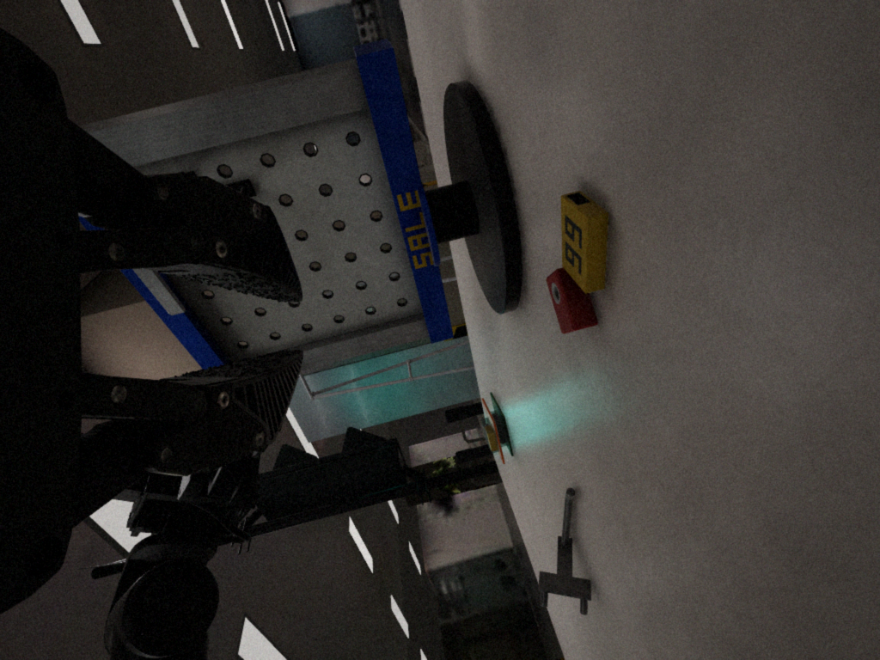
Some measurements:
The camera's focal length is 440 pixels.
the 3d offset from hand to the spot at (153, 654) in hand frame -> left: 18.7 cm, down: 27.1 cm and forward: 14.1 cm
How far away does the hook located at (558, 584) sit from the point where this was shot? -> around 29.0 cm
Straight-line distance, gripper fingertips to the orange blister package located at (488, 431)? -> around 34.8 cm
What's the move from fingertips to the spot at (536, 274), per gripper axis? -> right: 11.5 cm, up: 2.7 cm and forward: 4.2 cm
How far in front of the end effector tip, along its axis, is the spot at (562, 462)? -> around 9.9 cm
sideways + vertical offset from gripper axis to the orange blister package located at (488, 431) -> right: 8.7 cm and down: 11.9 cm
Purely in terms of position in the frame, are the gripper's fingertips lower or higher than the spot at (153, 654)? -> higher
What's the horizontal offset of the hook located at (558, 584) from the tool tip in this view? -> right: 13.5 cm
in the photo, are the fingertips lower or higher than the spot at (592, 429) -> higher
